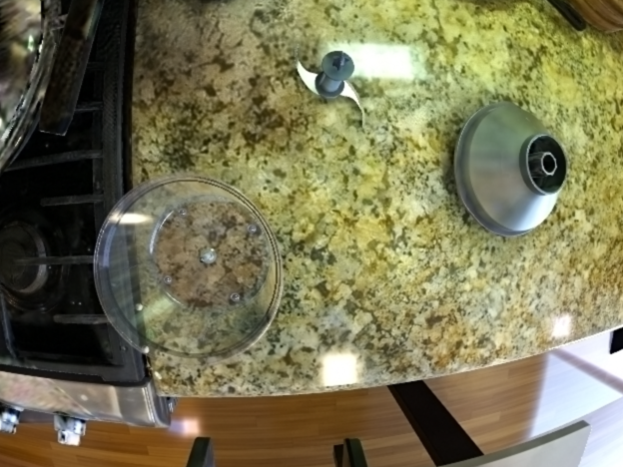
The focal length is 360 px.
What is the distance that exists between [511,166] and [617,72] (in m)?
0.352

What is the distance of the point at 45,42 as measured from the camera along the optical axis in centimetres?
21.1

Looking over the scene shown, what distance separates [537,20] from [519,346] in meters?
0.415

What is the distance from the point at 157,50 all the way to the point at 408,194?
11.56 inches

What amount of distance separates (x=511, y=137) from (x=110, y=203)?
1.222 ft

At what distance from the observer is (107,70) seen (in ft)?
0.945

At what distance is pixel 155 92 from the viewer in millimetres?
317

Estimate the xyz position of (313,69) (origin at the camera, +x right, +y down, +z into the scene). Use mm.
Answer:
(4, -161, 333)

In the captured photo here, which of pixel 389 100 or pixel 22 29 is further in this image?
pixel 389 100

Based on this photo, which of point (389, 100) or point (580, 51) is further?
point (580, 51)

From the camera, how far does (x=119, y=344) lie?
311 millimetres

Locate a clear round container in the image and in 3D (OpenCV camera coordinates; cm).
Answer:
[225, 279], at (-8.1, 4.4, 33.5)

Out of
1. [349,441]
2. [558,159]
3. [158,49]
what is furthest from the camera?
[158,49]

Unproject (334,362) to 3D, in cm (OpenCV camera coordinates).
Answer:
(2.5, 13.2, 35.6)

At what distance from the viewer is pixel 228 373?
1.133 feet

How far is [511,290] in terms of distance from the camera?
1.224 ft

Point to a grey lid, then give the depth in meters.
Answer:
[522,168], 0.279 meters

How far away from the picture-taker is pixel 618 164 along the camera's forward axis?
0.383 m

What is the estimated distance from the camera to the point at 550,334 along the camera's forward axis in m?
0.386
